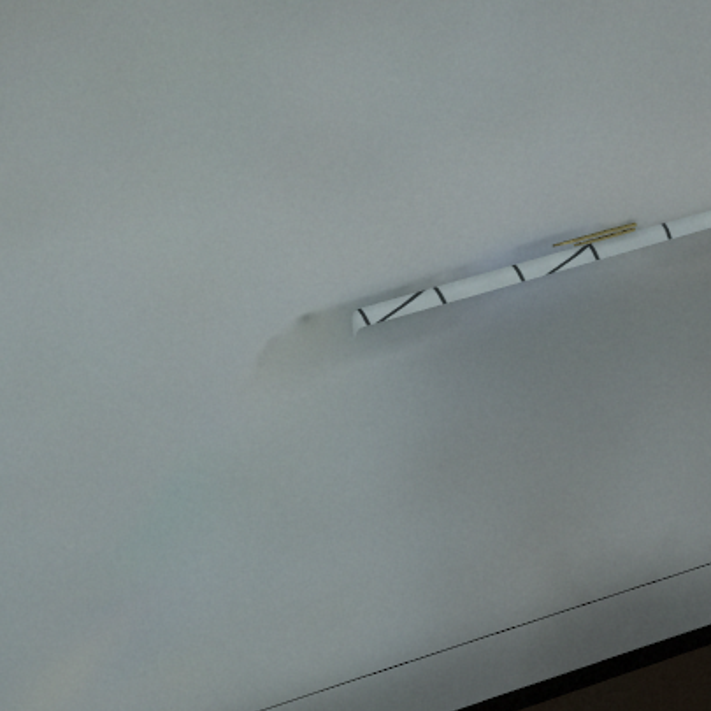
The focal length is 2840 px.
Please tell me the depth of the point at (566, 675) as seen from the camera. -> 313 centimeters
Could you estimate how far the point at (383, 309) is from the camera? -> 279 centimeters
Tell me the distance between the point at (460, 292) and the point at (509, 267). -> 6 centimeters
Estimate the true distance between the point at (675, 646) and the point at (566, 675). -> 13 centimeters
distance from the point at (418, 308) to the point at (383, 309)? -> 4 centimeters
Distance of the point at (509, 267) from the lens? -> 283 centimeters
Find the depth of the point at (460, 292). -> 282 centimeters
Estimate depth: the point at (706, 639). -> 317 centimeters
